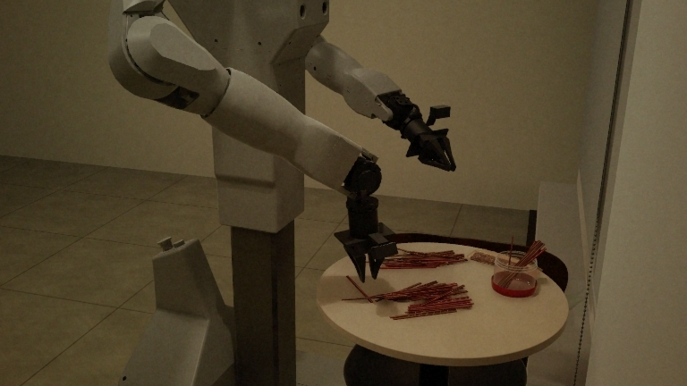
Query: Could you estimate how far point (149,93) is from the camera?
Result: 3.5 feet.
Query: Which object, point (166,355) or the clear container @ (509,280), has more distance to the camera?
Result: Point (166,355).
Query: Find the distance between point (401,100) and the camera.
Result: 5.4 feet.
Query: Given 4 feet, is point (165,267) nearer the camera than that? Return a boolean.
Result: False
Query: distance from camera to point (142,73)?
Result: 3.4 feet.
